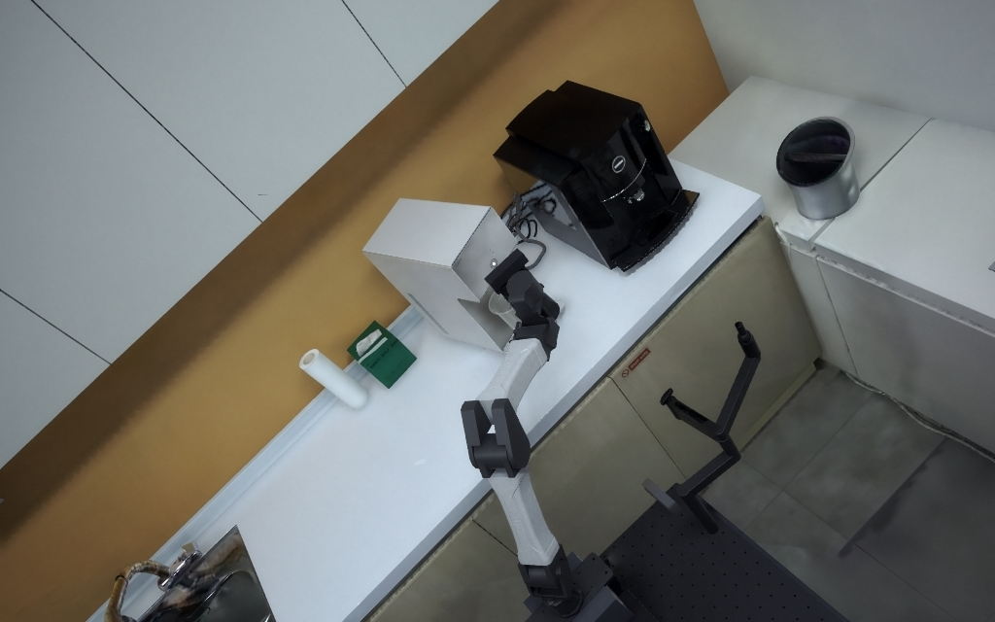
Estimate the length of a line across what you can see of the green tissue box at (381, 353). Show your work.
Physical span ≈ 15.8 cm
Edge pixels: (360, 335), (403, 373)
Span in pixels = √((403 − 360)² + (373 − 335)²) = 57 px
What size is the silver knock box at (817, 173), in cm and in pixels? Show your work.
Physical span ≈ 24.5 cm
Edge pixels: (812, 118), (822, 220)
Span in pixels = √((822 − 812)² + (220 − 118)²) = 102 px
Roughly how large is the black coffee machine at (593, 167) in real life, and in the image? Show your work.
Physical span ≈ 49.1 cm
Edge pixels: (541, 94), (652, 251)
Span in pixels = √((652 − 541)² + (251 − 94)²) = 192 px
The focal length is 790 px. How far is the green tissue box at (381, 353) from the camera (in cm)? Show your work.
Depth = focal length × physical span / span in pixels = 790 × 15.8 / 57 = 219.0 cm
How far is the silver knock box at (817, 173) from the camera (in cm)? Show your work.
Depth = focal length × physical span / span in pixels = 790 × 24.5 / 102 = 189.8 cm
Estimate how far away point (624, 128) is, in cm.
177.3
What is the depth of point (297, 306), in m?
2.075
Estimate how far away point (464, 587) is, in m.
1.949
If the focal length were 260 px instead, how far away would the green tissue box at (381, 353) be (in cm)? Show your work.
Depth = focal length × physical span / span in pixels = 260 × 15.8 / 57 = 72.1 cm
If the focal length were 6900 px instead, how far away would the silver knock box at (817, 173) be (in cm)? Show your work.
Depth = focal length × physical span / span in pixels = 6900 × 24.5 / 102 = 1657.4 cm
